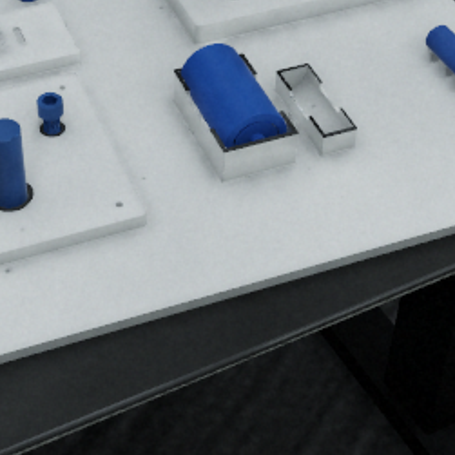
<question>How wide should I open the fingers to get around the large blue cylinder near (212, 93)?
1: 32 mm
2: 55 mm
3: 19 mm
4: 94 mm</question>
<answer>1</answer>
